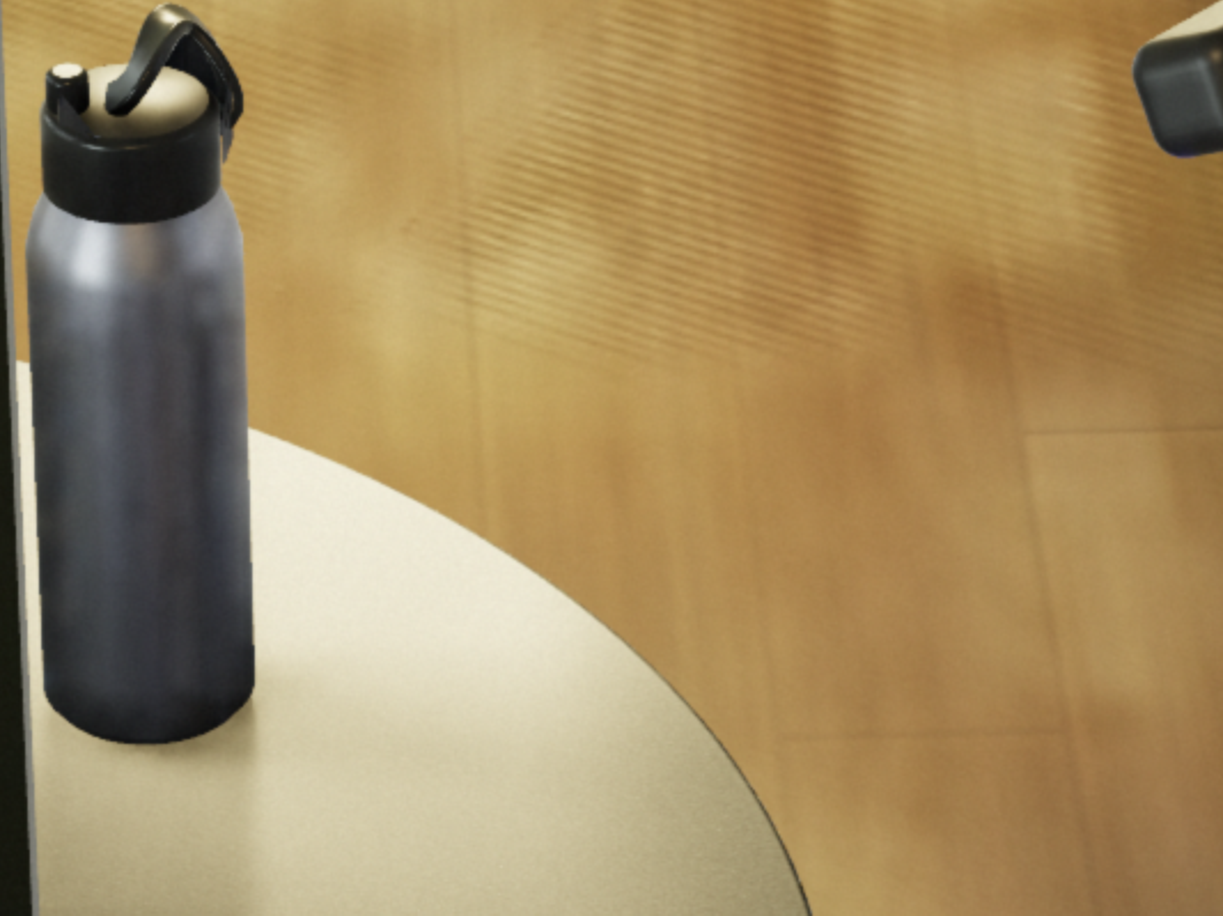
How far off is the grey water bottle at pixel (138, 577) from whoever took this picture? (in meters) Format: JSON

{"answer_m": 3.28}

How wide is the grey water bottle at pixel (138, 577) from the gripper's point of view? (in meters) Format: JSON

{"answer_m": 0.08}

